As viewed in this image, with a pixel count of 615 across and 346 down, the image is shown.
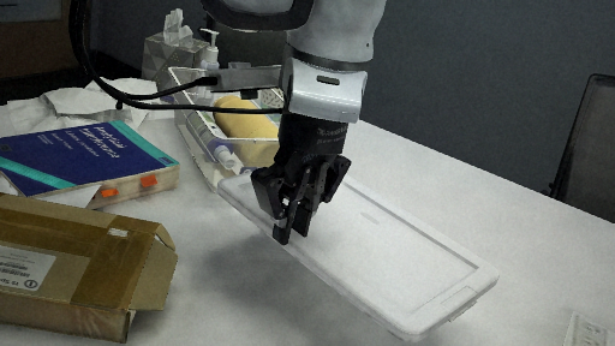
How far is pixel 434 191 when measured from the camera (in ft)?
3.631

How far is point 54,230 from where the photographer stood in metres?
0.606

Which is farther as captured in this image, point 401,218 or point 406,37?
point 406,37

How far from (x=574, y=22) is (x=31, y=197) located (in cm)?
196.3

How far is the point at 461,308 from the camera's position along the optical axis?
22.83 inches

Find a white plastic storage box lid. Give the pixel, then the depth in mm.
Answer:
(394, 258), 636 mm

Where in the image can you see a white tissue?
(185, 37)

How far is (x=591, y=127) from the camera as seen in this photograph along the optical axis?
146.6 cm

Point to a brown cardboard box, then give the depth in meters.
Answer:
(83, 252), 0.589 meters

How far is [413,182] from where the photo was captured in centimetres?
112.6

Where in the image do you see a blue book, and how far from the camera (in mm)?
(95, 155), 817 mm

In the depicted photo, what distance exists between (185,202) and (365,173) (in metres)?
0.416

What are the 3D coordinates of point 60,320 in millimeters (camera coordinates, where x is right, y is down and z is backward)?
(-256, 152, -545)

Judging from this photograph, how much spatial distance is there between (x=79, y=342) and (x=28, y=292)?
74 millimetres

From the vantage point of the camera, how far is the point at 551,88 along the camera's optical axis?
6.792 ft

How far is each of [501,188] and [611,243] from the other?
0.812 feet

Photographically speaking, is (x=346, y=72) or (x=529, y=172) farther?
(x=529, y=172)

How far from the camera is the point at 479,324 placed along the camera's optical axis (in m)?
0.739

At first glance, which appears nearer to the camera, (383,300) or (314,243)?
(383,300)

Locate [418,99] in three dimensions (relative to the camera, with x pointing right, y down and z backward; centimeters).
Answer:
(49.6, -33.0, -235.0)

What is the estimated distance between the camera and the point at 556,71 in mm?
2045
